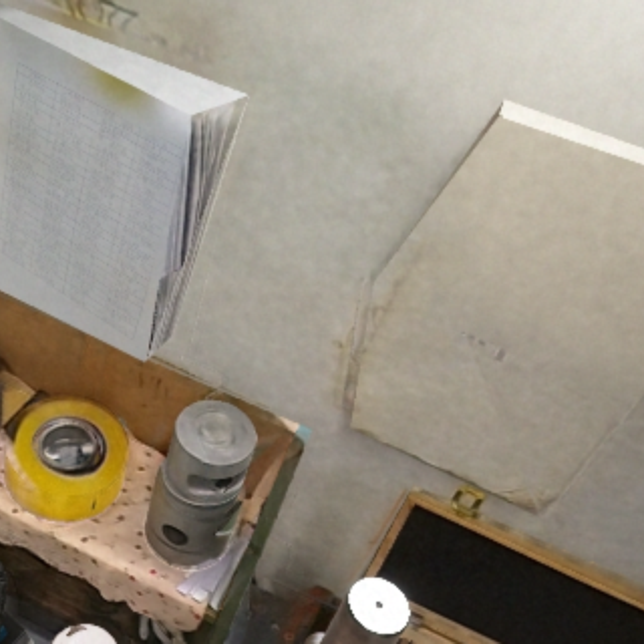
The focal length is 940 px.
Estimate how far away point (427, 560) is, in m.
1.033
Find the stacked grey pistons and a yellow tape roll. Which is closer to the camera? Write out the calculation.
Stacked grey pistons: at (214, 453), depth ~ 87.5 cm
Yellow tape roll: at (85, 473), depth ~ 98.4 cm
Depths: 87.5 < 98.4
Closer to the camera: stacked grey pistons
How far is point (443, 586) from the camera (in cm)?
104.4
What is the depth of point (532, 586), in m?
0.992
